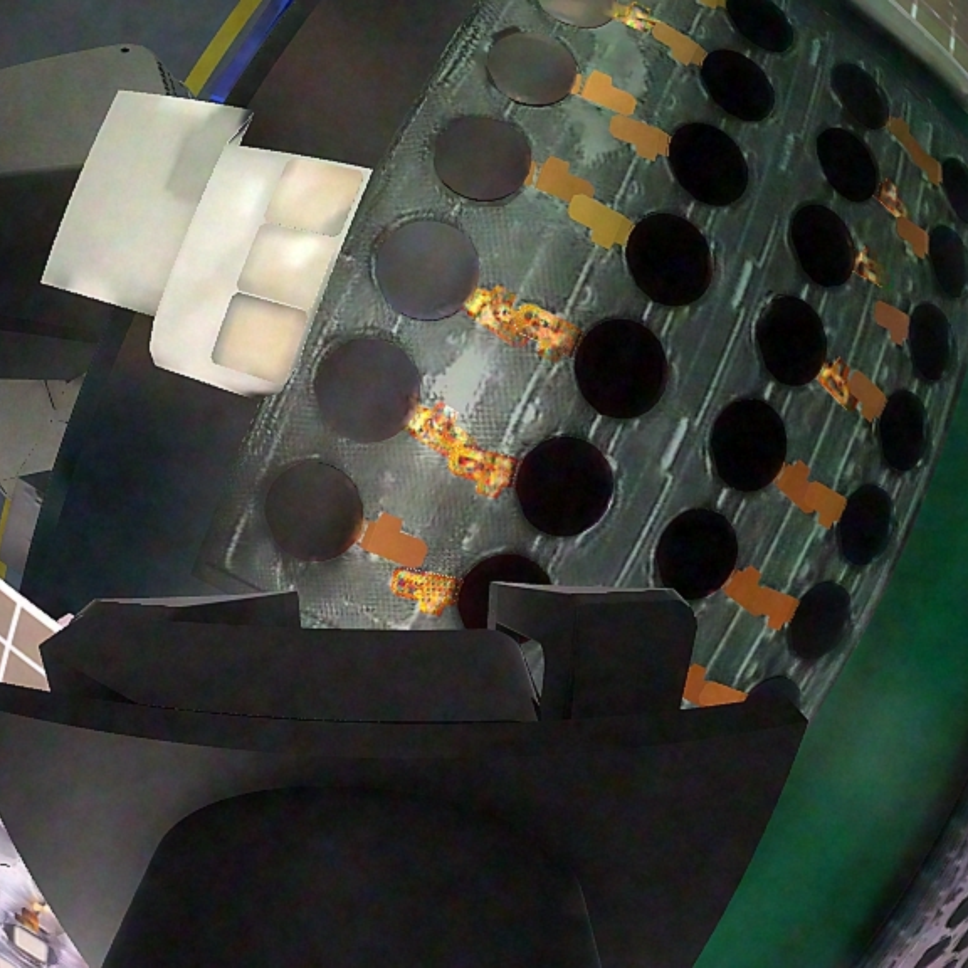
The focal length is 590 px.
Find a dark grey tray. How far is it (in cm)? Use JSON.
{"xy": [446, 350], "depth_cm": 22.9}
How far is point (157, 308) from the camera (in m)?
0.210
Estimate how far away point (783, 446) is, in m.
0.232
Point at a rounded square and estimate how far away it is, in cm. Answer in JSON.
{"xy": [244, 340], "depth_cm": 20.0}
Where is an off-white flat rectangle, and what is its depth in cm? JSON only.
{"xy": [135, 226], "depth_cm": 20.5}
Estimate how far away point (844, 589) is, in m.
0.242
